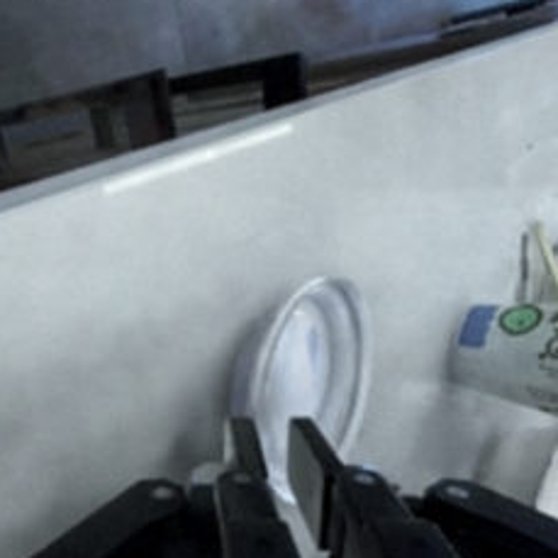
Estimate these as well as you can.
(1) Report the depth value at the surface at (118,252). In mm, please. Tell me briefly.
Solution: Estimated at 152 millimeters.
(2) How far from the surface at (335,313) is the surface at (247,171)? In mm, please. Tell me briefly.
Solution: Close to 81 millimeters.
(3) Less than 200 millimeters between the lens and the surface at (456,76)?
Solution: No
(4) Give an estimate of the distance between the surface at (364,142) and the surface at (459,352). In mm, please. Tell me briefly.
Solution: Straight line: 190 millimeters.
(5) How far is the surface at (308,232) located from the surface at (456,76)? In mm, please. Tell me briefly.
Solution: Around 161 millimeters, point to point.
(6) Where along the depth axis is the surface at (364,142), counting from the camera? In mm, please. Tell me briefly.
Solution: It's 265 millimeters away.
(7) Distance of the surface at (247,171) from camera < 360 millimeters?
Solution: Yes
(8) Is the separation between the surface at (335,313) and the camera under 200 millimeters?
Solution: No
